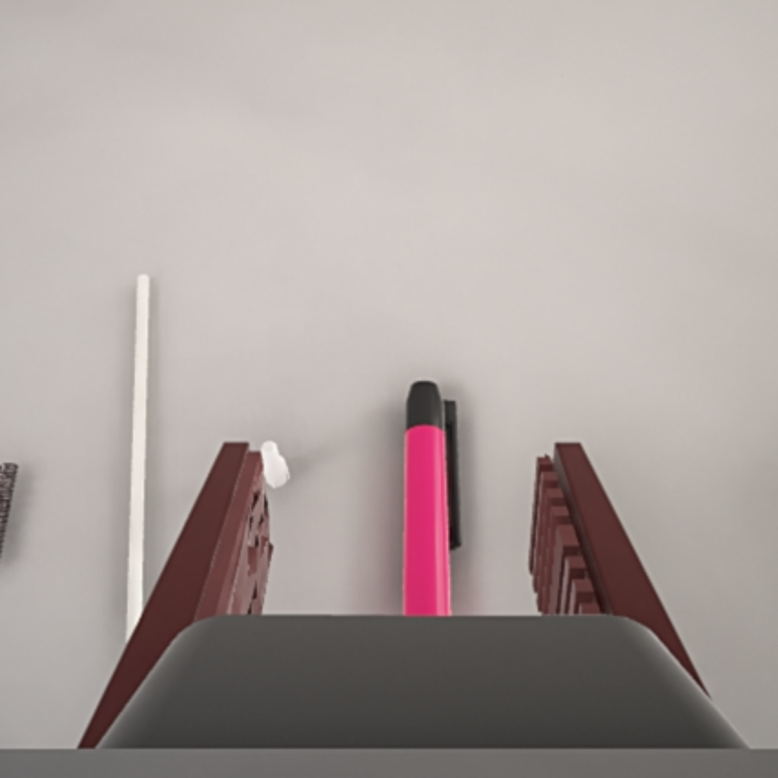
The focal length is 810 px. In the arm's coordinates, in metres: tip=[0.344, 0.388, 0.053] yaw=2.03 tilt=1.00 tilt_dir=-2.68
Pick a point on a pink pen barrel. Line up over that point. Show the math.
Pink pen barrel: pixel (432, 545)
Spot straight below the gripper: (399, 614)
Gap right in the picture: about 0.007 m
Gap up in the picture: about 0.011 m
Picture right, in the arm's axes = (cos(yaw), sin(yaw)) = (cos(2.03), sin(2.03)) = (-0.443, 0.896)
Picture up, in the arm's axes = (-sin(yaw), cos(yaw)) = (-0.896, -0.443)
Move = gap right * picture right + gap up * picture up = 0.007 * (-0.443, 0.896) + 0.011 * (-0.896, -0.443) = (-0.013, 0.001) m
Goal = tip + move = (0.344, 0.388) + (-0.013, 0.001) = (0.331, 0.389) m
Length of the move = sqrt((-0.013)^2 + 0.001^2) = 0.013 m
Lined up to begin with (within 0.02 m)? 0.013 < 0.02, so yes
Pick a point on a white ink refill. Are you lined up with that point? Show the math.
White ink refill: pixel (143, 285)
Spot straight below the gripper: (399, 614)
Gap right in the picture: about -0.070 m
Gap up in the picture: about 0.086 m
Picture right, in the arm's axes = (cos(yaw), sin(yaw)) = (cos(2.03), sin(2.03)) = (-0.443, 0.896)
Picture up, in the arm's axes = (-sin(yaw), cos(yaw)) = (-0.896, -0.443)
Move = gap right * picture right + gap up * picture up = -0.070 * (-0.443, 0.896) + 0.086 * (-0.896, -0.443) = (-0.046, -0.101) m
Goal = tip + move = (0.344, 0.388) + (-0.046, -0.101) = (0.298, 0.287) m
Length of the move = sqrt((-0.046)^2 + (-0.101)^2) = 0.111 m
Lined up (within 0.02 m)? 0.111 >= 0.02, so no
